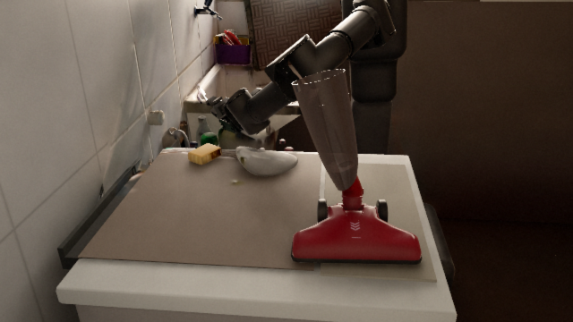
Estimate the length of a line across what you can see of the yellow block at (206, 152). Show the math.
Physical size ≈ 8.4 cm
Opposite edges: (190, 160), (219, 146)
Apparent size = sqrt((219 - 190)^2 + (160 - 146)^2) = 32 px
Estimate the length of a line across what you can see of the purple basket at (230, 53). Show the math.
Physical size ≈ 15.7 cm
Opposite edges: (215, 54), (251, 51)
Apparent size = sqrt((251 - 215)^2 + (54 - 51)^2) = 36 px
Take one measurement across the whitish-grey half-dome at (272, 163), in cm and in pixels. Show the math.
Physical size ≈ 14.0 cm
Opposite edges: (238, 159), (293, 167)
Apparent size = sqrt((293 - 238)^2 + (167 - 159)^2) = 56 px
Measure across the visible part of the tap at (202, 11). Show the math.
Physical size ≈ 9.4 cm
Opposite edges: (193, 10), (218, 14)
Apparent size = sqrt((218 - 193)^2 + (14 - 10)^2) = 25 px
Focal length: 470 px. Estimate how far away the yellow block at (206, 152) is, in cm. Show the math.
Depth = focal length * physical size / apparent size = 470 * 8.4 / 32 = 123.4 cm
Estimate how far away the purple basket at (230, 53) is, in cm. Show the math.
Depth = focal length * physical size / apparent size = 470 * 15.7 / 36 = 205.0 cm
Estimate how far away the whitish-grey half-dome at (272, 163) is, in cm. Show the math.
Depth = focal length * physical size / apparent size = 470 * 14.0 / 56 = 117.5 cm
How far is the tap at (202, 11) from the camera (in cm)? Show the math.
Depth = focal length * physical size / apparent size = 470 * 9.4 / 25 = 176.7 cm
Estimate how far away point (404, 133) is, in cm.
227.2
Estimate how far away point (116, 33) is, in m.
1.14
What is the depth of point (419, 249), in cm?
82.8
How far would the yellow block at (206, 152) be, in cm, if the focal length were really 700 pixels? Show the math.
Depth = focal length * physical size / apparent size = 700 * 8.4 / 32 = 183.8 cm
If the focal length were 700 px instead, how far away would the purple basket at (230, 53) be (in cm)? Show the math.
Depth = focal length * physical size / apparent size = 700 * 15.7 / 36 = 305.3 cm
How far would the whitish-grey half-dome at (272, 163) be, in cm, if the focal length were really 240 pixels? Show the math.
Depth = focal length * physical size / apparent size = 240 * 14.0 / 56 = 60.0 cm
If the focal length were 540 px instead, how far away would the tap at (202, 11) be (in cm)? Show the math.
Depth = focal length * physical size / apparent size = 540 * 9.4 / 25 = 203.0 cm
